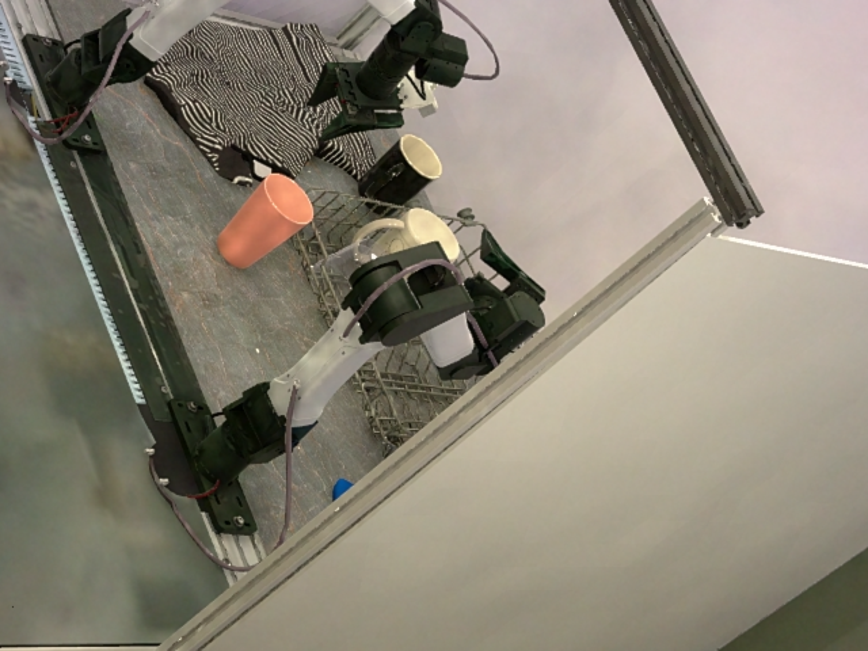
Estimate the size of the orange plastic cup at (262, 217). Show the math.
Actual span ≈ 14.7 cm
Edges: (219, 250), (302, 188)
Span in pixels = √((302 - 219)² + (250 - 188)²) = 104 px
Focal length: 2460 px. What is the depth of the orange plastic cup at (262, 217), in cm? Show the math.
Distance from the camera = focal length × actual span / span in pixels = 2460 × 14.7 / 104 = 347.7 cm
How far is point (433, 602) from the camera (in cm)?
295.3
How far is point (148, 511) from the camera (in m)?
3.056
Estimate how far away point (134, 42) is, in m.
3.351
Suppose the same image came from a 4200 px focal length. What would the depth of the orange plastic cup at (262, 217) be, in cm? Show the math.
Distance from the camera = focal length × actual span / span in pixels = 4200 × 14.7 / 104 = 593.7 cm
